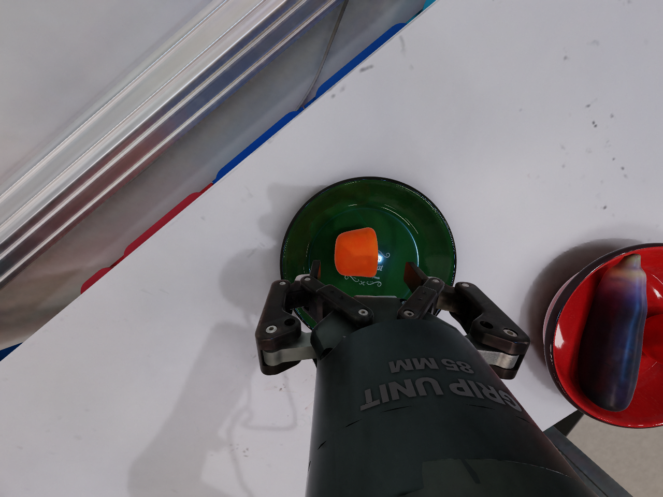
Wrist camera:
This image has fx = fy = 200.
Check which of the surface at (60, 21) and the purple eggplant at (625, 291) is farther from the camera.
purple eggplant at (625, 291)
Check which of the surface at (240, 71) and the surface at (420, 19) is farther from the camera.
surface at (240, 71)
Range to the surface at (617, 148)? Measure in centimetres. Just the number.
26.5
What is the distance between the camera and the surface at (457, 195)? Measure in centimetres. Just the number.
27.3
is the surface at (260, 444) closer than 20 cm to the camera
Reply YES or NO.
NO
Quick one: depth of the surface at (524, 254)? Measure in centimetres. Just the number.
27.9
